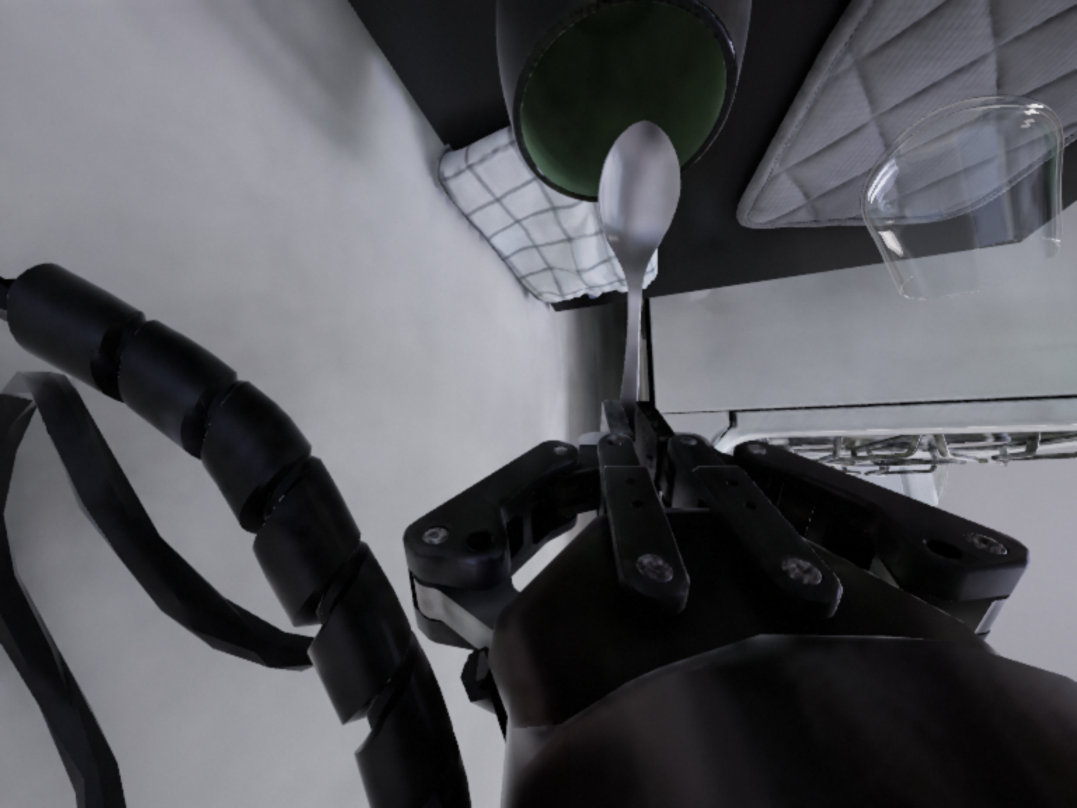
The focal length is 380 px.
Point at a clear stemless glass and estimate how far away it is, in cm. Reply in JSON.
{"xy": [989, 225], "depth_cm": 21.5}
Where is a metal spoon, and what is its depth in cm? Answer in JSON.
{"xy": [638, 153], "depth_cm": 15.9}
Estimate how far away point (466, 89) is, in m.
0.252
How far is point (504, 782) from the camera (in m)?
0.051
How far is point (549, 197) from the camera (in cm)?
32.5
